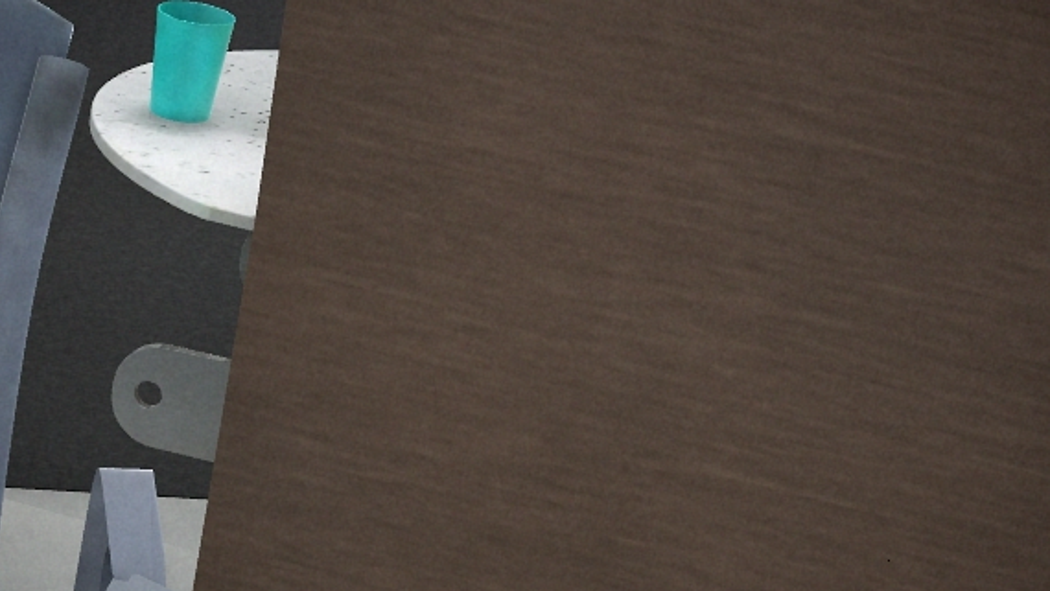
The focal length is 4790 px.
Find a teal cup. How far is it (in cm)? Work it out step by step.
Location: (177, 89)
Opposite edges: (155, 53), (220, 70)
Span in the image = sqrt((220 - 155)**2 + (70 - 53)**2) = 67 px
Actual span ~ 4.2 cm
Depth = focal length * actual span / span in the image = 4790 * 4.2 / 67 = 300.3 cm
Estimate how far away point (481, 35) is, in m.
2.750
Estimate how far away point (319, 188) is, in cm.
279.8
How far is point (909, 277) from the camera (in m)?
2.734
